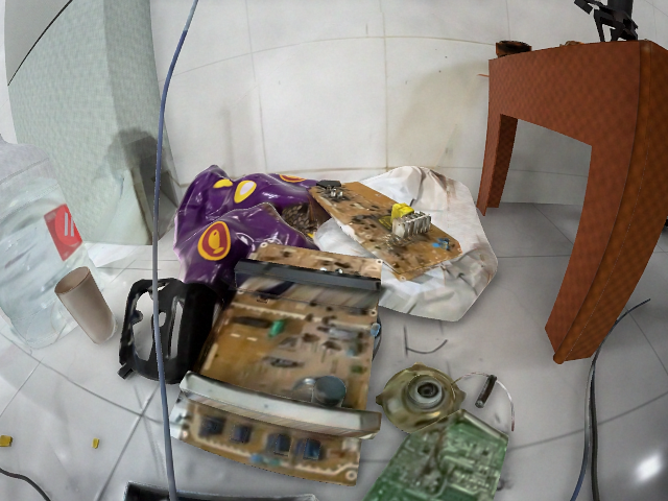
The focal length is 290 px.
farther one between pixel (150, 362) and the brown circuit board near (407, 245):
the brown circuit board near (407, 245)
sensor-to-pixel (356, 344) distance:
12 in
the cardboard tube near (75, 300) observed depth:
12 in
